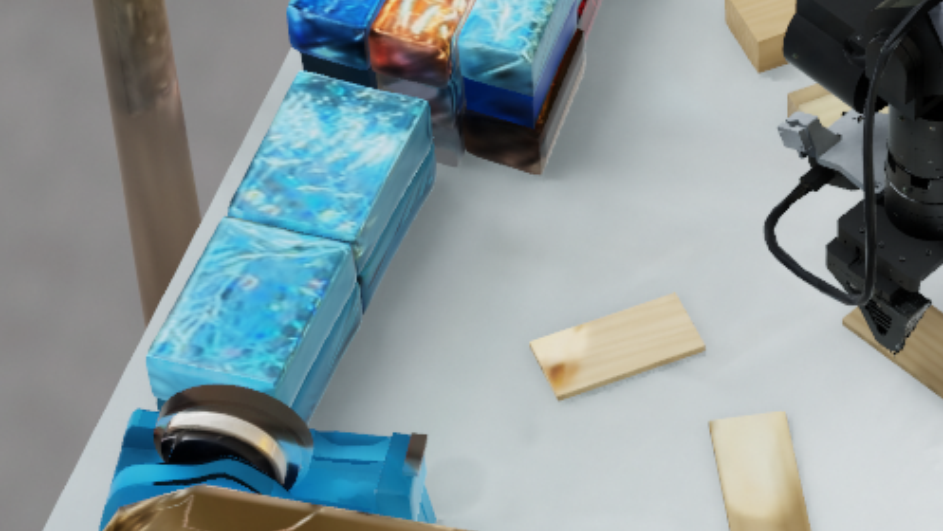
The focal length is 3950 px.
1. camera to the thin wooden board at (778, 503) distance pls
2.34 metres
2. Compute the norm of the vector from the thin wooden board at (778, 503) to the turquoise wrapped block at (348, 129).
0.36 metres
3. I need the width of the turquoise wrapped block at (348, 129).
0.09 metres
